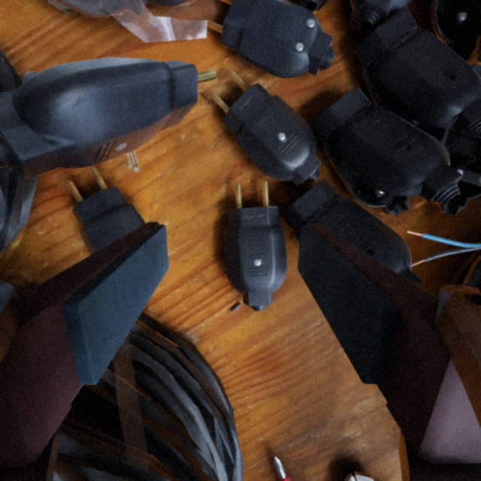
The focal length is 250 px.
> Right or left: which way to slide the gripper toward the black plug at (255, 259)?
right
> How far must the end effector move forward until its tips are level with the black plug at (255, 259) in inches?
Close to 2.1 inches.
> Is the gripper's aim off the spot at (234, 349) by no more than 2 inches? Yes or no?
no
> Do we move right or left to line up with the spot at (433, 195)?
Right, judging by the image.
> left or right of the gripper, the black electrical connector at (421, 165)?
Right, that's it.
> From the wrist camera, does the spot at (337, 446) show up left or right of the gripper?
Right, judging by the image.
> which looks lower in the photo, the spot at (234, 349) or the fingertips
The spot at (234, 349) is lower in the photo.
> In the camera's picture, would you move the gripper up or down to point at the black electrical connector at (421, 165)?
Move the hand up.
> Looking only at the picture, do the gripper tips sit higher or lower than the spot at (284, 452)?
The gripper tips are higher in the picture.
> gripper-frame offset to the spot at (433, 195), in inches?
The gripper should go 4.1 inches right, 0.7 inches up and 1.1 inches forward.
